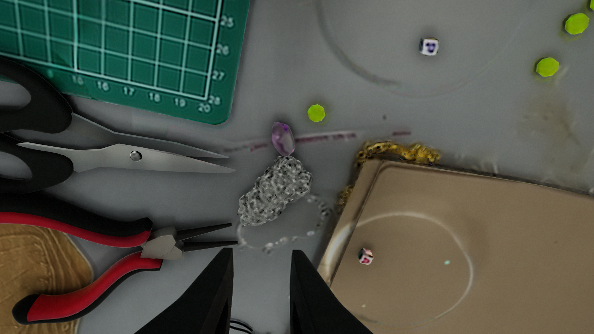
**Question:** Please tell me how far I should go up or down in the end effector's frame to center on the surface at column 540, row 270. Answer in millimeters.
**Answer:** The up/down offset of the surface at column 540, row 270 from the tool axis, in gripper coordinates, is 55 mm down.

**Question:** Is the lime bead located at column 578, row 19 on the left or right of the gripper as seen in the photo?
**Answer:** Right, judging by the image.

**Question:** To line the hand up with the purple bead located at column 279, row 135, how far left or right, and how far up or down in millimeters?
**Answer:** 6 mm to the right and 20 mm up, then it's aligned.

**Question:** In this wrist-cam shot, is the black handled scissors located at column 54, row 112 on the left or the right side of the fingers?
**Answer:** Left, as far as I can tell.

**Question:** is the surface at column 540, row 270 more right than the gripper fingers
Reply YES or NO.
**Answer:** YES

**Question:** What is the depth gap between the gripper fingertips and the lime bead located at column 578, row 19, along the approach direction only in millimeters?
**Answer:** About 55 mm, forward only.

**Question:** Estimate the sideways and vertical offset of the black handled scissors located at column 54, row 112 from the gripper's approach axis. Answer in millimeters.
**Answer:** In the gripper's own frame, pointing the fingers straight at the black handled scissors located at column 54, row 112 calls for a shift of 81 mm to the left and 31 mm up.

